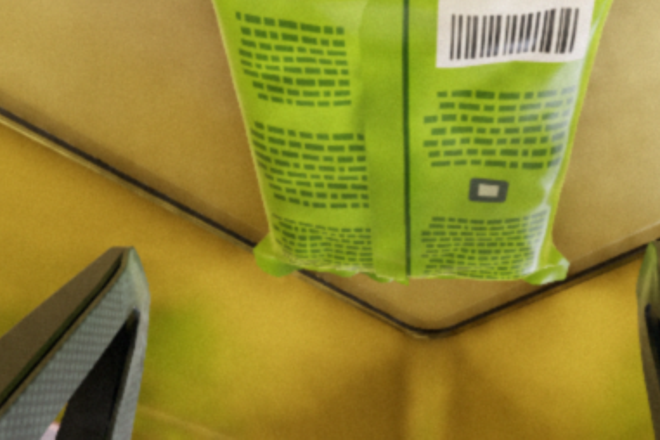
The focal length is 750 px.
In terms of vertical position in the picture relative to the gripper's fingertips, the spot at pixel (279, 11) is further up.
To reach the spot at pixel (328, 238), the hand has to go left.
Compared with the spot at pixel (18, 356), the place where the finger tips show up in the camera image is higher.
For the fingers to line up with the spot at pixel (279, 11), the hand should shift 0.019 metres to the left.
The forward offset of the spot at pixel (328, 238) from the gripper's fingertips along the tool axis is 0.028 metres.
